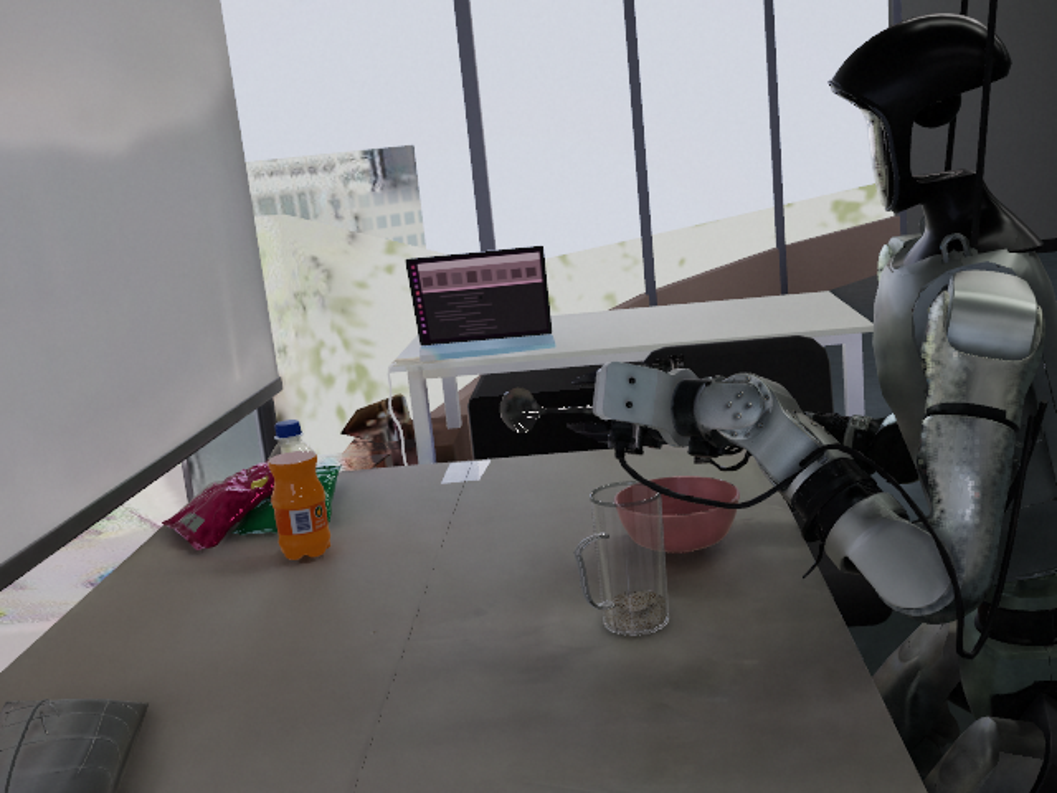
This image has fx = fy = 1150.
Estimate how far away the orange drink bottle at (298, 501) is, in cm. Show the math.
Actual span ~ 13.5 cm
Edges: (290, 437), (305, 555)
Apparent span = sqrt((305 - 290)**2 + (555 - 437)**2) = 119 px
Distance from the camera = focal length * actual span / apparent span = 1150 * 13.5 / 119 = 130.5 cm
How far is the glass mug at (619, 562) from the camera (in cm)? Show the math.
Actual span ~ 13.7 cm
Edges: (614, 482), (624, 634)
Apparent span = sqrt((624 - 614)**2 + (634 - 482)**2) = 152 px
Distance from the camera = focal length * actual span / apparent span = 1150 * 13.7 / 152 = 103.7 cm
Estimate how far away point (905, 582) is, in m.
0.81
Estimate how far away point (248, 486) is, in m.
1.49
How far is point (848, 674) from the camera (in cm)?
92.6
